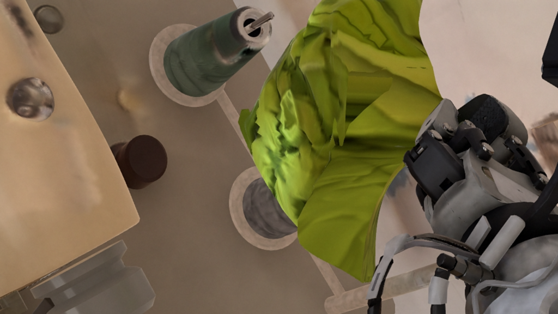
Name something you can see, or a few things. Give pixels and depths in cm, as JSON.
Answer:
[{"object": "green thread cone", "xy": [194, 49], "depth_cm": 108.5}]

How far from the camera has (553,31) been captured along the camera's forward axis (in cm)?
62.5

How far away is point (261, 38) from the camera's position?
3.450 feet

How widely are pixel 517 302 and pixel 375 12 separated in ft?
0.86

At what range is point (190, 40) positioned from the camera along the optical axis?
3.586ft

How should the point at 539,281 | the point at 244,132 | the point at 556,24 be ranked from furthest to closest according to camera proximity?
the point at 244,132
the point at 556,24
the point at 539,281

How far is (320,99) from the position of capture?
0.80 meters

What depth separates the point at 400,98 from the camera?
0.77m

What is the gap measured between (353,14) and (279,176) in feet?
0.42

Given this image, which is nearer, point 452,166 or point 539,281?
point 539,281

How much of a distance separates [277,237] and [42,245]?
1.126ft

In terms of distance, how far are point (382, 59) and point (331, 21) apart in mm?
39

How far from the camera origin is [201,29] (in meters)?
1.09

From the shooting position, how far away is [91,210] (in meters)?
0.84

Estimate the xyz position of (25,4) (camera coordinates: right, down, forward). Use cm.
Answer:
(-16.9, -10.2, 87.4)

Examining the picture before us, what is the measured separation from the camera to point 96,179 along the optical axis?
84.3 cm

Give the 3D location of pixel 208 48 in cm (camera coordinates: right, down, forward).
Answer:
(-5.7, -8.9, 107.2)

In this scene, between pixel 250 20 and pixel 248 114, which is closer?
pixel 248 114
